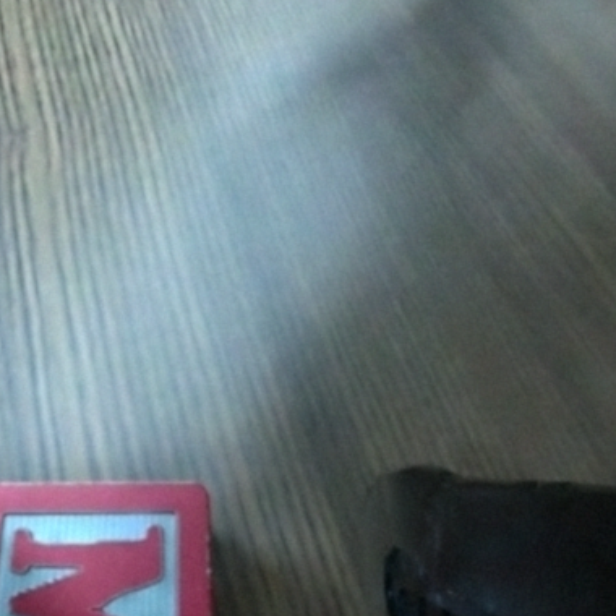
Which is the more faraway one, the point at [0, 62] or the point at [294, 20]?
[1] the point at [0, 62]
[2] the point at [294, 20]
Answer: [2]
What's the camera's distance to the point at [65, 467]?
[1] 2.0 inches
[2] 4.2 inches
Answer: [2]
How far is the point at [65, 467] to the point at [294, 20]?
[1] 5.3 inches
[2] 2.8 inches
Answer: [1]
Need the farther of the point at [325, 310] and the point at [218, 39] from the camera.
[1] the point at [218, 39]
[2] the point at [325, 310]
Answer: [1]
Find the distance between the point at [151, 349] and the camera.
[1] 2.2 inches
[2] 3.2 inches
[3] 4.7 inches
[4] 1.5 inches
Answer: [3]
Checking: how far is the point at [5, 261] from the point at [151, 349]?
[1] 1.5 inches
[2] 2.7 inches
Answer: [1]
